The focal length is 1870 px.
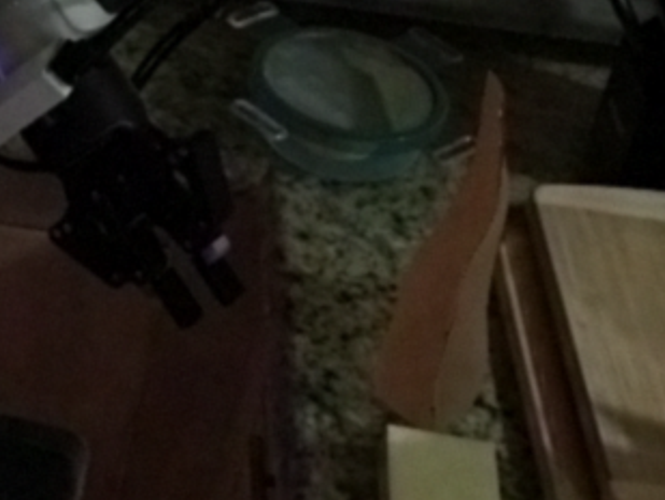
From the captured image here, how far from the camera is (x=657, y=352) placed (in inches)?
49.12

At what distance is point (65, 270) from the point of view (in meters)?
1.46

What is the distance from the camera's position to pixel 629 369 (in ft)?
4.02

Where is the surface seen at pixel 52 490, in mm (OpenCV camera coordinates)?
(-83, 71, 554)

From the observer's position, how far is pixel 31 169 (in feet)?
3.76

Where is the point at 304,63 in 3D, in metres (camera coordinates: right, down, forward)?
(-0.021, -0.140, 1.404)

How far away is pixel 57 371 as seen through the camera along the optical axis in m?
1.52

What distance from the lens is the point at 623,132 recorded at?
4.685ft

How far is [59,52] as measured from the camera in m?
1.04

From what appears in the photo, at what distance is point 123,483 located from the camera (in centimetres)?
160.7

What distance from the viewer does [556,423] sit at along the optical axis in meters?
1.20

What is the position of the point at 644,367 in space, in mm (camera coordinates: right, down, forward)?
(205, 77, 1231)
